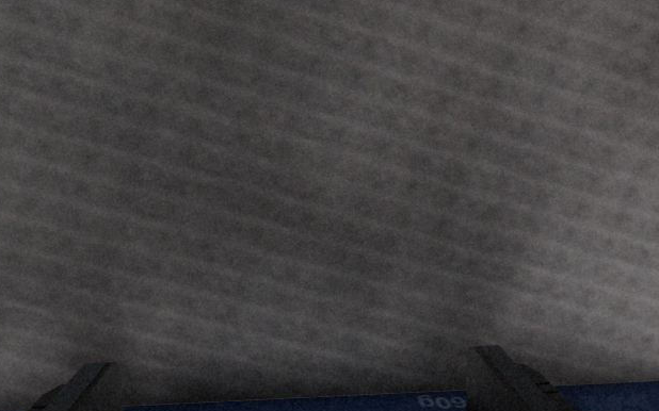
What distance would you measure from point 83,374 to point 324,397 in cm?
6.4

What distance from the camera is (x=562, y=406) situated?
4.58 inches

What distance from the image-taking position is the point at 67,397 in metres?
0.116

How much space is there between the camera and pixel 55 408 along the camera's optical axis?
11.2 cm

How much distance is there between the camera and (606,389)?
16.0 cm

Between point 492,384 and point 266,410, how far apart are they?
2.41 inches

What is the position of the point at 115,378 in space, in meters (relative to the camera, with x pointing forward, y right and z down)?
(0.135, -0.051, 0.041)

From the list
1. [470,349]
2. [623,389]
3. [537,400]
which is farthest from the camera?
[623,389]

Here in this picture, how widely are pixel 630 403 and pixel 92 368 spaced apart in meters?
0.137

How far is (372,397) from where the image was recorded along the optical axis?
0.158 meters

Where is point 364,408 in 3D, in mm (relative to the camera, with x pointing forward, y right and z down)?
(153, 9, 54)

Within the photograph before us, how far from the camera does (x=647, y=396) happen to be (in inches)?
6.13

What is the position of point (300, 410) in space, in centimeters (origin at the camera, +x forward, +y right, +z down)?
(15.2, -0.8, 5.5)

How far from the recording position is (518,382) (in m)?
0.118

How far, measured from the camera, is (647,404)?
0.499ft

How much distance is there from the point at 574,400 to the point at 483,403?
0.130 feet

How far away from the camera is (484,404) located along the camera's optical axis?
0.427ft

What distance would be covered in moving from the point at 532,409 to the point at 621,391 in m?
0.068

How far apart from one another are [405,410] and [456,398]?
1.6cm

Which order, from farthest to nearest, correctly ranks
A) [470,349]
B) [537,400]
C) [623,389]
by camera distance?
[623,389]
[470,349]
[537,400]

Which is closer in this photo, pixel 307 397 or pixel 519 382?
pixel 519 382

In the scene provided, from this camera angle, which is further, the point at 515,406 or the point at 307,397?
the point at 307,397

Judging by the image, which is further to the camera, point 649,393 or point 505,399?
point 649,393
